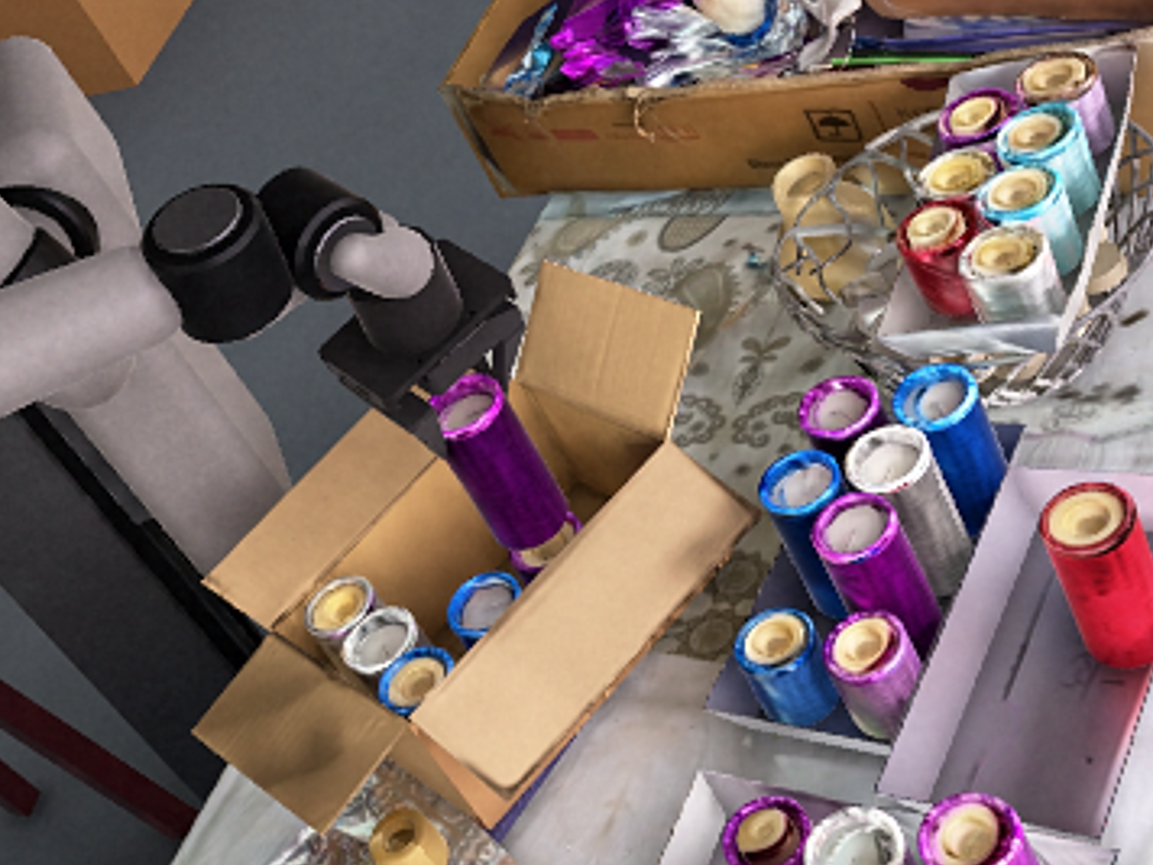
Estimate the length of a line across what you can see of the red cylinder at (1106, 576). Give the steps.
Actual span ≈ 5.0 cm
Endpoints: (1065, 593), (1152, 558)
Span in pixels = √((1152 - 1065)² + (593 - 558)²) = 94 px
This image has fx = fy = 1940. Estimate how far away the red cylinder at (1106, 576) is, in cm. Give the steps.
Depth = focal length · actual span / span in pixels = 1940 · 5.0 / 94 = 103.2 cm
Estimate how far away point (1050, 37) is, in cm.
140.1
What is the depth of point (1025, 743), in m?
1.110
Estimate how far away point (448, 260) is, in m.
1.109
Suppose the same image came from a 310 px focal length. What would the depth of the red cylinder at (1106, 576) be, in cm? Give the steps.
Depth = focal length · actual span / span in pixels = 310 · 5.0 / 94 = 16.5 cm
